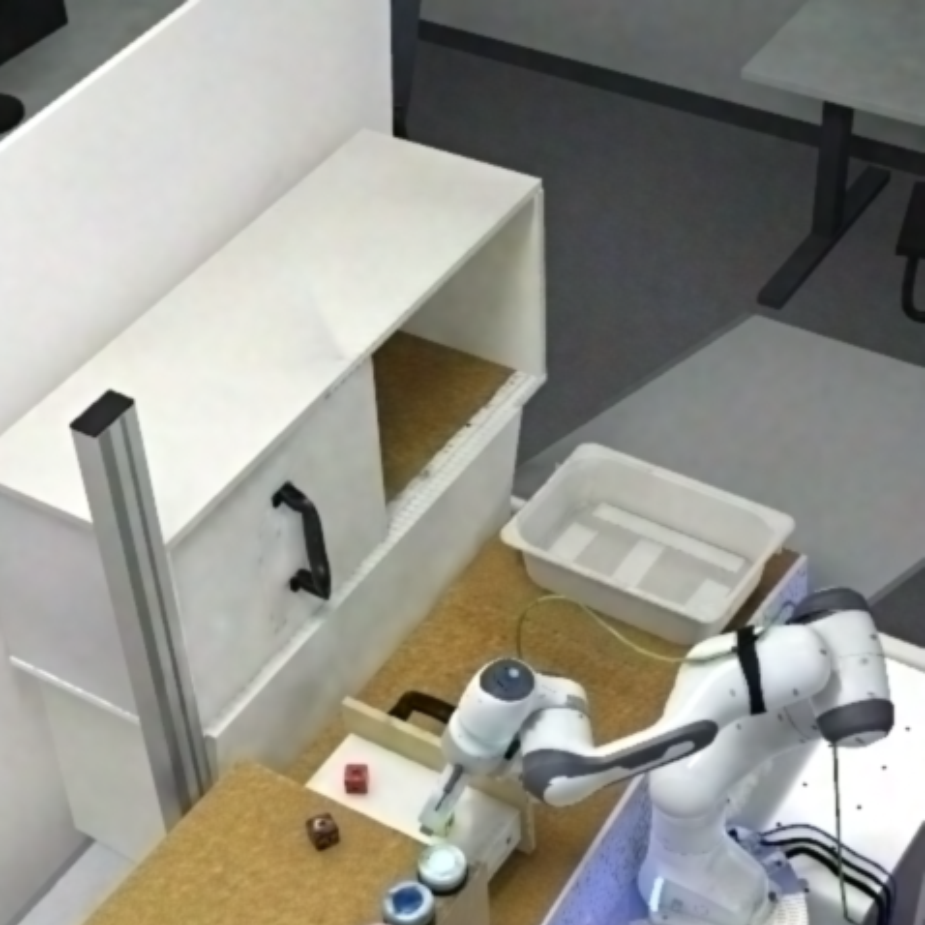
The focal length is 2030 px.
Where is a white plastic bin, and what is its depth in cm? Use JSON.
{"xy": [649, 556], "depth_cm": 347.9}
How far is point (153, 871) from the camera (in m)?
2.825
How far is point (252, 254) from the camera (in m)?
3.153
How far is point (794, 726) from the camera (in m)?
2.819
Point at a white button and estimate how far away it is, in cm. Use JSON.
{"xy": [432, 864], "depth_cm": 274.5}
